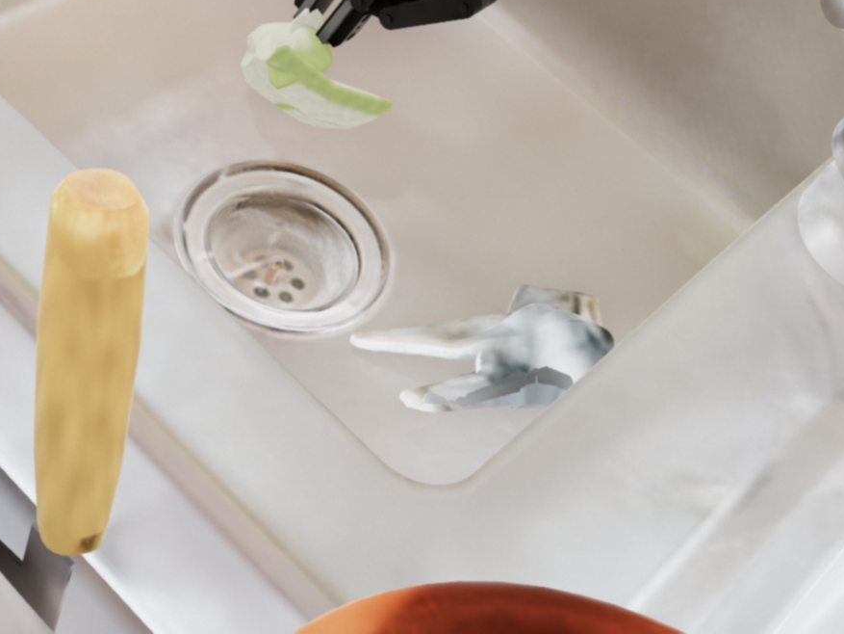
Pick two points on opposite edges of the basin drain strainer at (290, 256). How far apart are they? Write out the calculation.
Actual span ≈ 8.6 cm
Edge pixels: (203, 242), (358, 268)
Apparent span = √((358 - 203)² + (268 - 242)²) = 157 px
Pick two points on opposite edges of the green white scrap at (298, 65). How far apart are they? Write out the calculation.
Actual span ≈ 7.2 cm
Edge pixels: (265, 24), (347, 127)
Apparent span = √((347 - 265)² + (127 - 24)²) = 132 px
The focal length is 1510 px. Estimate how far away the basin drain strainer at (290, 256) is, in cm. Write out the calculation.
Depth = focal length × actual span / apparent span = 1510 × 8.6 / 157 = 82.7 cm
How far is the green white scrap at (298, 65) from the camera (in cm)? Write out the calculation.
Depth = focal length × actual span / apparent span = 1510 × 7.2 / 132 = 82.4 cm
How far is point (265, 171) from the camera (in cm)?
83.6
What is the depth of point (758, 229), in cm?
52.3
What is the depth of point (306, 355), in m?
0.76
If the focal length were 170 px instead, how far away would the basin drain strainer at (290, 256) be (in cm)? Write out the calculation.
Depth = focal length × actual span / apparent span = 170 × 8.6 / 157 = 9.3 cm
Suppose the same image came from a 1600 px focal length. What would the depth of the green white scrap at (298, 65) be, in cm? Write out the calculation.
Depth = focal length × actual span / apparent span = 1600 × 7.2 / 132 = 87.3 cm
